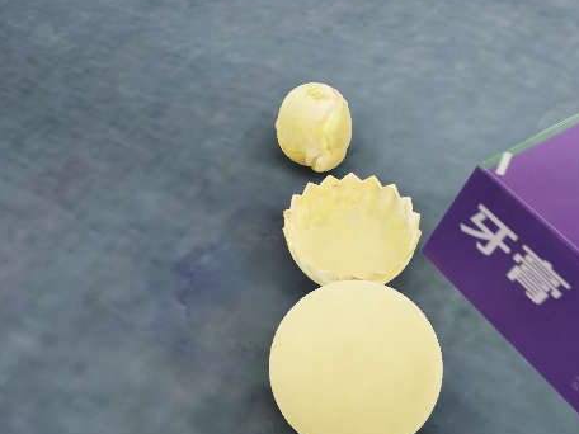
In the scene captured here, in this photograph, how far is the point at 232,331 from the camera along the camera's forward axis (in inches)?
10.92

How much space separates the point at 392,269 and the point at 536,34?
18.5 cm

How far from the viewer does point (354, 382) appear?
0.212 meters

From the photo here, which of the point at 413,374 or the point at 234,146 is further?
the point at 234,146

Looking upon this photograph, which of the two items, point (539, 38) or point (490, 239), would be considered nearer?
point (490, 239)

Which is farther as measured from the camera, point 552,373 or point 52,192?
point 52,192

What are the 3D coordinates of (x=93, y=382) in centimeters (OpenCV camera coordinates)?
(-6.4, 5.4, 26.5)

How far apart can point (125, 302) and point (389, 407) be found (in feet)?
0.370

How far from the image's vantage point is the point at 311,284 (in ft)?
0.953

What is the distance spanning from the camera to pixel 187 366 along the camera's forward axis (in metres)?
0.268

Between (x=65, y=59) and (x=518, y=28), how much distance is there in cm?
21.9

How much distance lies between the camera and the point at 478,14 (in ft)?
1.321

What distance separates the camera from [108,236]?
0.307 m

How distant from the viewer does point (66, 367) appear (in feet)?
0.882

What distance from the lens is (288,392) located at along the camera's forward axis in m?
0.222

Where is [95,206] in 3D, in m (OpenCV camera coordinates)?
(-0.076, -0.004, 0.318)

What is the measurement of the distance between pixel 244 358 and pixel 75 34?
0.671ft
